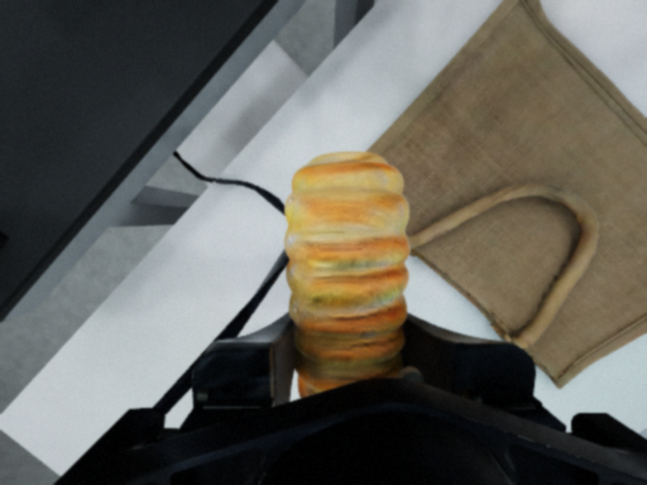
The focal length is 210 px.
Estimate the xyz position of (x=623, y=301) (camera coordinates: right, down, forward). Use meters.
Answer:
(0.358, 0.070, 0.251)

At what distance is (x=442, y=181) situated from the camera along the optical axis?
0.24m

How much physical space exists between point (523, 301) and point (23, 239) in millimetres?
510

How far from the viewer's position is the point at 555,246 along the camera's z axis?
9.65 inches

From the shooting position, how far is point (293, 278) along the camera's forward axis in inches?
4.10

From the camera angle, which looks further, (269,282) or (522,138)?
(522,138)

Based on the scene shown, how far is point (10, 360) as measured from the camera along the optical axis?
1094 mm

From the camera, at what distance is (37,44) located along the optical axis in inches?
6.57

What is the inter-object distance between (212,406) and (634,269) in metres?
0.44

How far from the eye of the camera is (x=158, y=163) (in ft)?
0.72

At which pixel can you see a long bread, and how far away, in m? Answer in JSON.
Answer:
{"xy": [350, 262], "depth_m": 0.097}

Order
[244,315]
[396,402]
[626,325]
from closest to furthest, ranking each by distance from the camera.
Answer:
[396,402] < [244,315] < [626,325]

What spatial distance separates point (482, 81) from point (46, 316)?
186.8 cm

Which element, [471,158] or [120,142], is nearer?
[120,142]

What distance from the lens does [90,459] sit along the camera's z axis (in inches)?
1.98

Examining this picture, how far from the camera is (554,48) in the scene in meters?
0.23

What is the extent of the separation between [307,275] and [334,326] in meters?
0.03

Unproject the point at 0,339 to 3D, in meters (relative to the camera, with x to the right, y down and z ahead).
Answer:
(-1.661, 0.497, 1.081)
